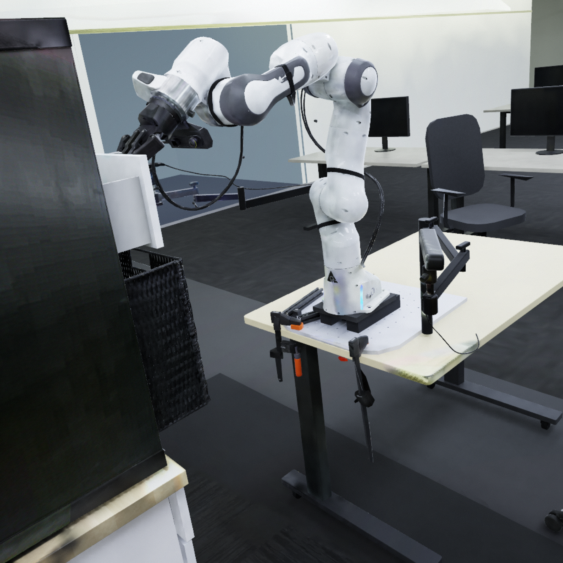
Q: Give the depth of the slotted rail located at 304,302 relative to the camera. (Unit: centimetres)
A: The depth of the slotted rail located at 304,302 is 187 cm.
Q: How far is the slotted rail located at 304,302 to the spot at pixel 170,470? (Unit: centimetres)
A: In the real scene, the slotted rail located at 304,302 and the spot at pixel 170,470 are separated by 92 cm, point to point.
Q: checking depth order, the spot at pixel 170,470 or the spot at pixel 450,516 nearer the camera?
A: Comparing how far the spot at pixel 170,470 and the spot at pixel 450,516 are from the camera, the nearer is the spot at pixel 170,470.
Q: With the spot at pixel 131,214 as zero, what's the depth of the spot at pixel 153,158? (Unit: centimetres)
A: The front-to-back separation from the spot at pixel 131,214 back to the spot at pixel 153,158 is 32 cm.
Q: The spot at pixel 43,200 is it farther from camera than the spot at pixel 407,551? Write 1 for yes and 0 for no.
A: 0
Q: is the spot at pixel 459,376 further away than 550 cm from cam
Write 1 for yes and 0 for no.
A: 0
